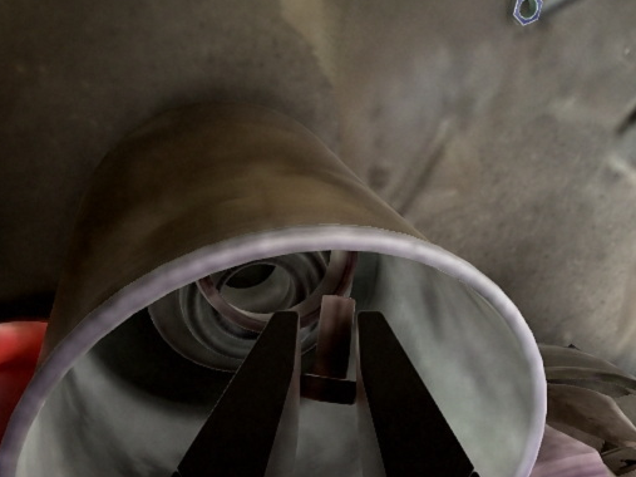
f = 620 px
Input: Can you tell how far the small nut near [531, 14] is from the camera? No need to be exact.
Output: 18 cm.
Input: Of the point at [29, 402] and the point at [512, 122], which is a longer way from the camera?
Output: The point at [512, 122].
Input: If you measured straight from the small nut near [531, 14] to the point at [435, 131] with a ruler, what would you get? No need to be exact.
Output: 4 cm.
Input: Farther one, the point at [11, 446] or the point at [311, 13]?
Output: The point at [311, 13].
